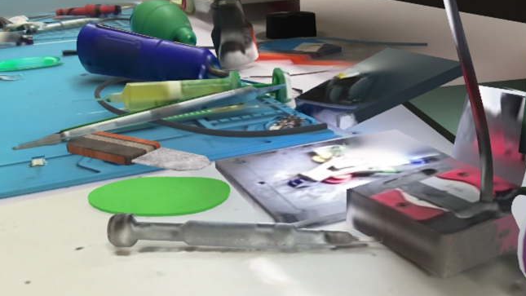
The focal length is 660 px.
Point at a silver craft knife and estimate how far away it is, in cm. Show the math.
Pixel: (136, 118)
Opposite edges: (39, 142), (285, 84)
Apparent span = √((285 - 39)² + (142 - 84)²) = 253 px
True span ≈ 17.4 cm
Distance from the camera = focal length × true span / apparent span = 660 × 17.4 / 253 = 45.4 cm
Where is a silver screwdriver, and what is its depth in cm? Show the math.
Pixel: (260, 236)
Opposite edges: (106, 229), (350, 233)
Apparent span = √((350 - 106)² + (233 - 229)²) = 244 px
True span ≈ 10.4 cm
Distance from the camera = focal length × true span / apparent span = 660 × 10.4 / 244 = 28.1 cm
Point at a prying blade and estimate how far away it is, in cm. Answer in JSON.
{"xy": [97, 149], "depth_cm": 38.4}
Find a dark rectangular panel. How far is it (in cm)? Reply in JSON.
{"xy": [349, 108], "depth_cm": 42.7}
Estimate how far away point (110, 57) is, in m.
0.55
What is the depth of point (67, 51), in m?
0.68
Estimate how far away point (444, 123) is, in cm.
41.5
